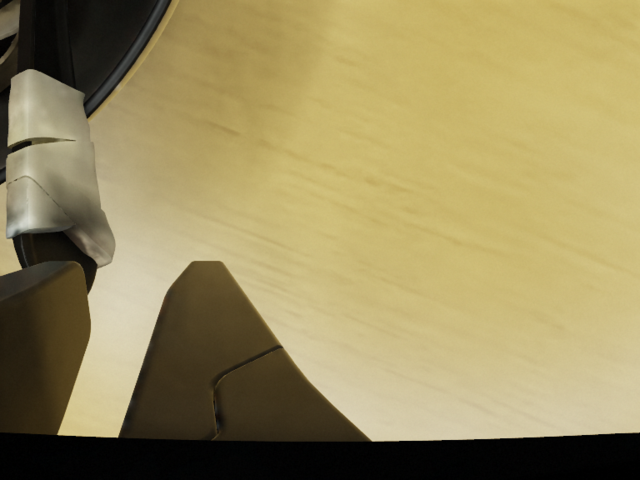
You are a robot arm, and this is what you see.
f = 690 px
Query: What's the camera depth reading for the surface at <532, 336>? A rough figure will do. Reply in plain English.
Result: 0.22 m from the camera.
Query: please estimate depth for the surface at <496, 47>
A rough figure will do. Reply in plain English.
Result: It's roughly 0.20 m from the lens.
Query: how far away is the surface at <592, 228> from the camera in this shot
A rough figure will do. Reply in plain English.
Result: It's about 0.21 m away.
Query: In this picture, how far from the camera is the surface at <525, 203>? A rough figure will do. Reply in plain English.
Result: Close to 0.21 m.
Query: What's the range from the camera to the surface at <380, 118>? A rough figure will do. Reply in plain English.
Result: Roughly 0.20 m from the viewpoint.
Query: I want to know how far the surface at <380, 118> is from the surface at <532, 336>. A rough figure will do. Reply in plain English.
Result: It comes to 0.08 m.
